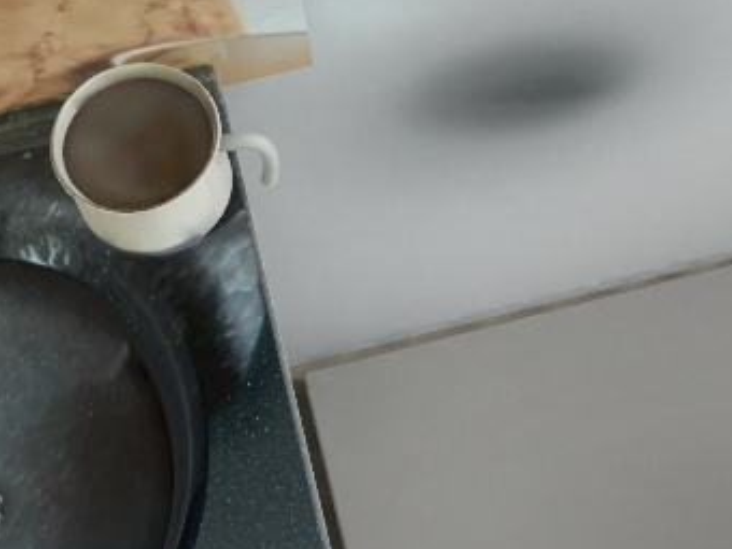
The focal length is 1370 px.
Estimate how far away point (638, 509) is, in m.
1.866
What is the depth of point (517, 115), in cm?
147.5
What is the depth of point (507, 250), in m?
1.835
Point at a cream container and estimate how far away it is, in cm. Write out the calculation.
Location: (134, 121)
Endpoints: (99, 73), (211, 228)
Apparent size = sqrt((211 - 99)^2 + (228 - 73)^2) = 191 px
True size: about 16.1 cm
Depth = focal length * true size / apparent size = 1370 * 16.1 / 191 = 115.5 cm
